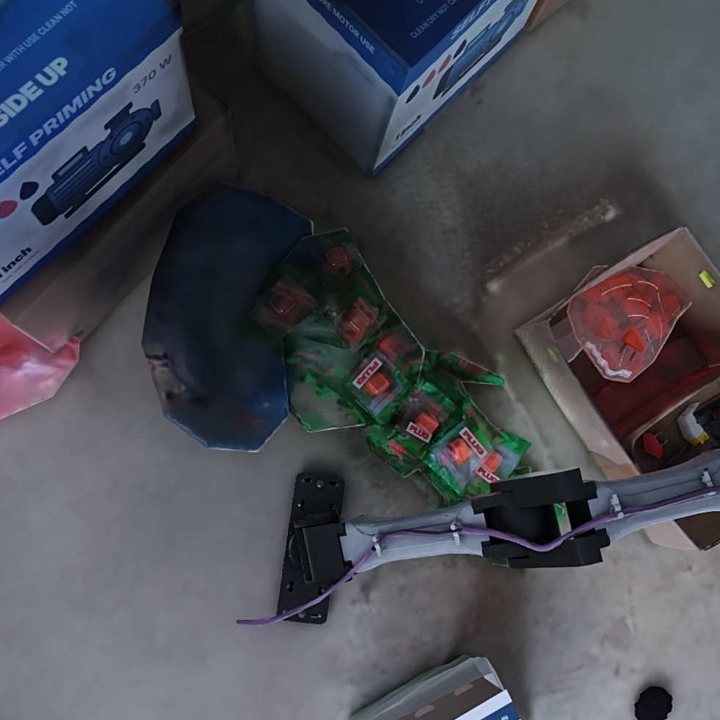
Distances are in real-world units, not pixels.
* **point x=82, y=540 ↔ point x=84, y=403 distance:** 19 cm.
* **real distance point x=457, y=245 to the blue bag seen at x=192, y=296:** 43 cm.
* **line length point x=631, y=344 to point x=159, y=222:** 69 cm.
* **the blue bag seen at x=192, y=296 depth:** 95 cm.
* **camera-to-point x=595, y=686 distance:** 107 cm.
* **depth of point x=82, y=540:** 102 cm.
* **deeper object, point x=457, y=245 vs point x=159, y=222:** Point x=457, y=245.
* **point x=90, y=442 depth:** 105 cm.
